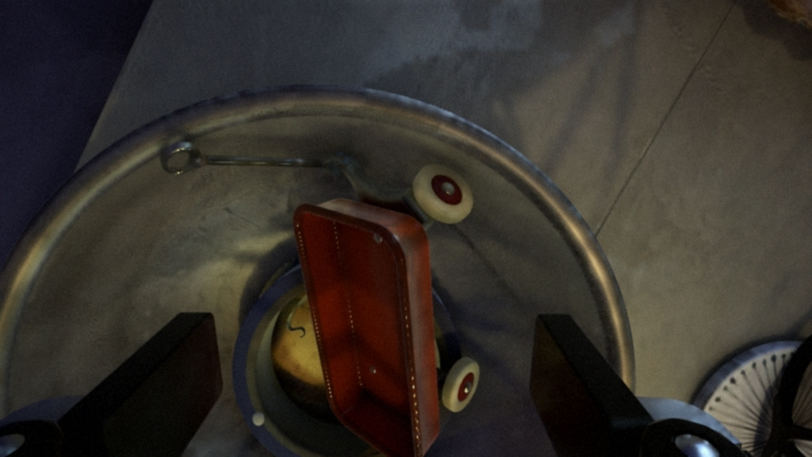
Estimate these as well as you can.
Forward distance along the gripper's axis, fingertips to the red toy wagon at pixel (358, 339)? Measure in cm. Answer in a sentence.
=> Along the gripper's pointing direction, the red toy wagon at pixel (358, 339) lies ahead of the fingertips by 6.3 cm.
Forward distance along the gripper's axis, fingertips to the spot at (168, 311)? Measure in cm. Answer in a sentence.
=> Along the gripper's pointing direction, the spot at (168, 311) lies ahead of the fingertips by 6.4 cm.
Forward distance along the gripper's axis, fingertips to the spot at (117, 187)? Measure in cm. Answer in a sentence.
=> Along the gripper's pointing direction, the spot at (117, 187) lies ahead of the fingertips by 2.2 cm.
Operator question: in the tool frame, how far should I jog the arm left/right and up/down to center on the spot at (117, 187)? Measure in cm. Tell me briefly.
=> It's 7.4 cm to the left and 3.3 cm up.
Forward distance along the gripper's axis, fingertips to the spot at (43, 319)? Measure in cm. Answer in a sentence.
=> Along the gripper's pointing direction, the spot at (43, 319) lies ahead of the fingertips by 2.1 cm.
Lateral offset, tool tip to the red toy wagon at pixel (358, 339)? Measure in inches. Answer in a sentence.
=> The left/right gap between the gripper fingers and the red toy wagon at pixel (358, 339) measures 0.5 in to the left.
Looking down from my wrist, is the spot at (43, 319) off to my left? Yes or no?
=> yes
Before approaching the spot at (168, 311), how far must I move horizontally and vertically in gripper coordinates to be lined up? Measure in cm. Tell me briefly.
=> It's 9.0 cm to the left and 2.5 cm down.
